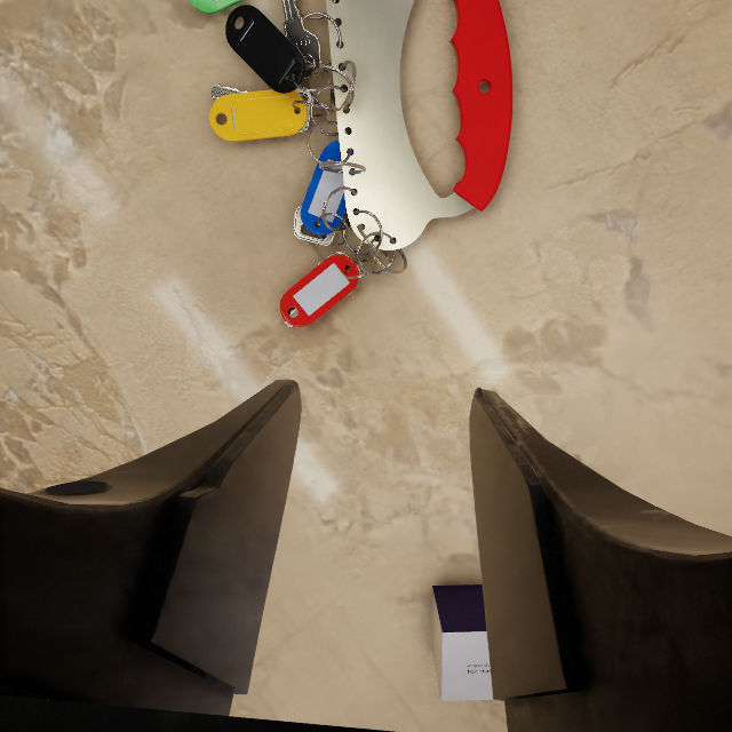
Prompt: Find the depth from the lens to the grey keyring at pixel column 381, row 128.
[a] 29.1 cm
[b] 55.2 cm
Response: [a]

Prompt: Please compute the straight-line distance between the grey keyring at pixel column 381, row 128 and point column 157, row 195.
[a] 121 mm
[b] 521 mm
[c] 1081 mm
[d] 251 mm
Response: [a]

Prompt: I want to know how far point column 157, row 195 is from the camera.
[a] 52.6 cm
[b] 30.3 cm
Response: [b]

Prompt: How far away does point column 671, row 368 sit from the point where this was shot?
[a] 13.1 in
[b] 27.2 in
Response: [a]

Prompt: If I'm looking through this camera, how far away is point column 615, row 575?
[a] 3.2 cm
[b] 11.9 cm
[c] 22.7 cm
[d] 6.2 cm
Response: [d]

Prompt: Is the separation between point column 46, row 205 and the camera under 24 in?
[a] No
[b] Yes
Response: [b]

